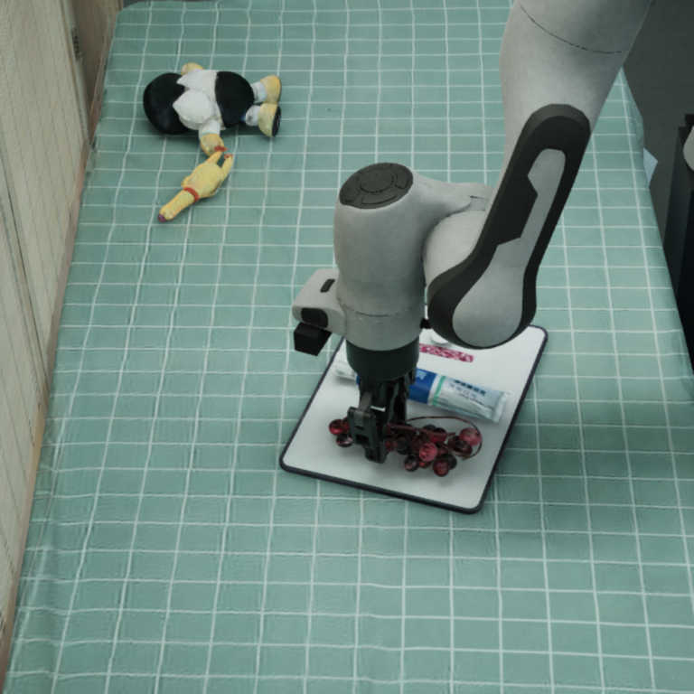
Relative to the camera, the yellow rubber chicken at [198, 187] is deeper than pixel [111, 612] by 0.47 meters.
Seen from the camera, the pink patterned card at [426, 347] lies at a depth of 1.97 meters.
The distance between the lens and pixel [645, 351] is 1.97 meters.
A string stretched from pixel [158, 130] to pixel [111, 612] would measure 0.82 meters.
